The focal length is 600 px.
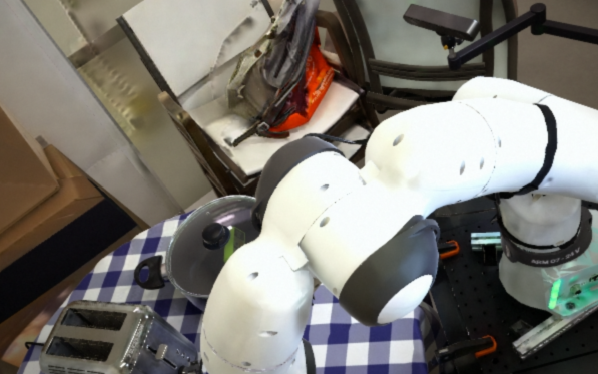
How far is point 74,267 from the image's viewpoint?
165.8 centimetres

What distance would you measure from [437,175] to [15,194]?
4.434 feet

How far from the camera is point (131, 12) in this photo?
6.018ft

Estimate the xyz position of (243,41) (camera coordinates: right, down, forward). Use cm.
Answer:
(-18.7, -49.4, 202.8)

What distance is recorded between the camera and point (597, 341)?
95.4 cm

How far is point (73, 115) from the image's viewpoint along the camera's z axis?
6.419ft

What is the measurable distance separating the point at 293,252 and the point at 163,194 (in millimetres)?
1807

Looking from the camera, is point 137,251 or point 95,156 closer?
point 137,251

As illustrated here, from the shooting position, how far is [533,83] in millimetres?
2379

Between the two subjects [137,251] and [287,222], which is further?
[137,251]

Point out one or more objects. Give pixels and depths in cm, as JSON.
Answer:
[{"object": "rucksack", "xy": [244, 91], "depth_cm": 181.1}, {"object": "black cooking pot", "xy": [154, 272], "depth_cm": 122.6}]

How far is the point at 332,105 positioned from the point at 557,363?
103.2cm

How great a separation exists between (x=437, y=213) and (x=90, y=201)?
949 mm

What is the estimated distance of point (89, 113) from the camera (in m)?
1.983

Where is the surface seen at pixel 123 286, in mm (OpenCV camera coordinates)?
(-403, 228, 1374)

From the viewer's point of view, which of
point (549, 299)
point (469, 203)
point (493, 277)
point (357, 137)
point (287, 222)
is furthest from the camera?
point (357, 137)

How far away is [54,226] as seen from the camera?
5.191 ft

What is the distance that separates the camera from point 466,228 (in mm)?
1162
